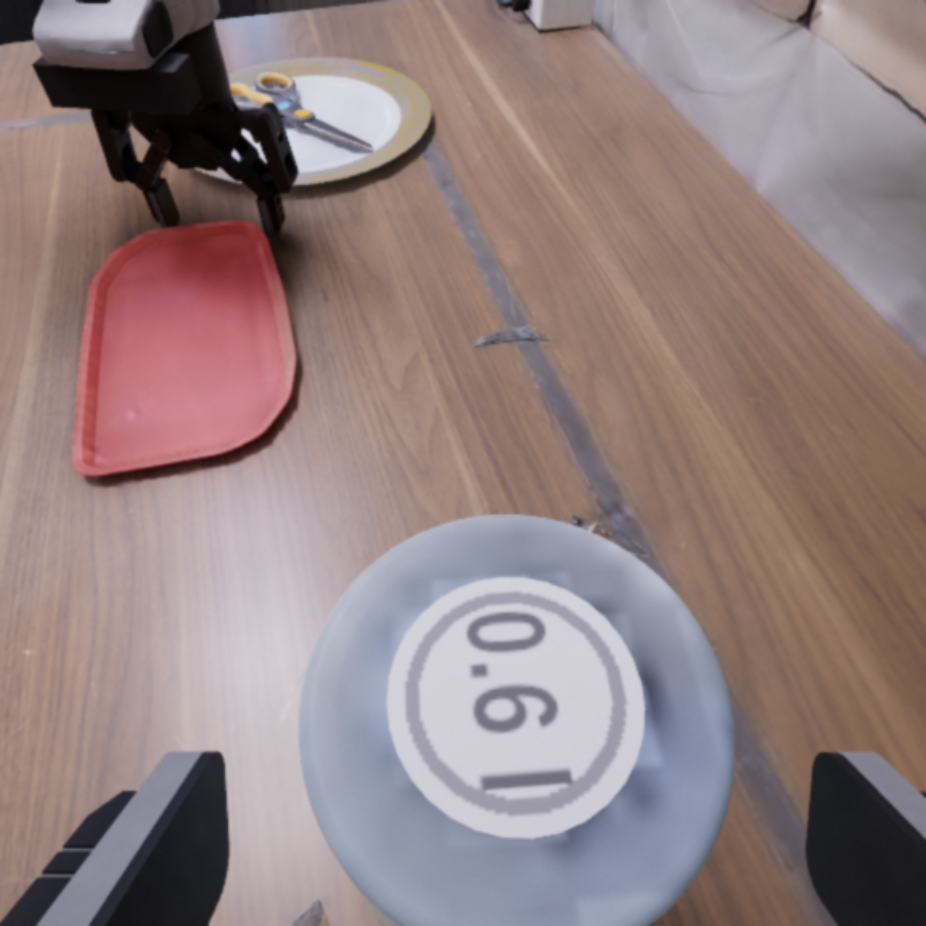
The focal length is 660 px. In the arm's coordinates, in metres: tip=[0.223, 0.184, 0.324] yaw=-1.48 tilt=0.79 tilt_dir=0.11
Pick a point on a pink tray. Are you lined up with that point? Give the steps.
Pink tray: at (204, 362)
Where the gripper would land if lowered straight down: (484, 894)
Offset right in the image ≈ -0.195 m
Offset up in the image ≈ 0.321 m
Image right, in the arm's axes = (cos(yaw), sin(yaw)) = (cos(-1.48), sin(-1.48)) = (0.091, -0.996)
Image up, in the arm's axes = (-sin(yaw), cos(yaw)) = (0.996, 0.091)
Move = offset right * image right + offset up * image up = -0.195 * (0.091, -0.996) + 0.321 * (0.996, 0.091) = (0.302, 0.223) m
Target = tip + move = (0.223, 0.184) + (0.302, 0.223) = (0.525, 0.407) m
Length of the move = sqrt(0.302^2 + 0.223^2) = 0.375 m
Lined up (within 0.02 m)? 0.375 >= 0.02, so no
